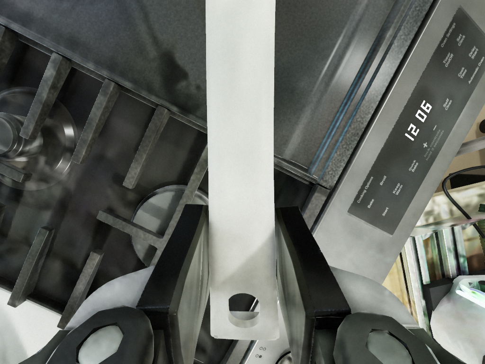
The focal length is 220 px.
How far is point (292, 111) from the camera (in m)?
0.229
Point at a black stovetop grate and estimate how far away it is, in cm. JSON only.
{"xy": [87, 142], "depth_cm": 22.3}
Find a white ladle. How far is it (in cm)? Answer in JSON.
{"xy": [238, 123], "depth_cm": 5.7}
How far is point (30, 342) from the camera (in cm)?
27.2
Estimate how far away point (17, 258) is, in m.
0.272
